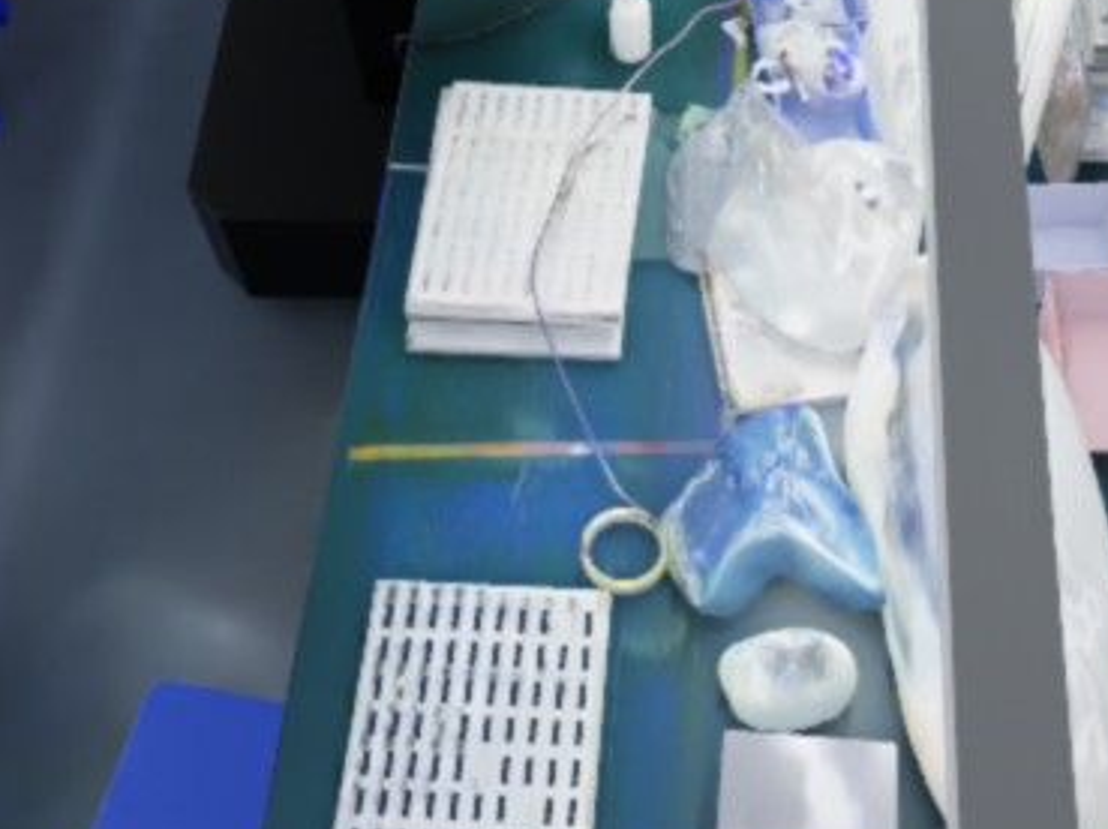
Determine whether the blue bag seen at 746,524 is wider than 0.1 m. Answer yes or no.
yes
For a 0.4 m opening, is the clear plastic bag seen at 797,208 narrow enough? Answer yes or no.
yes
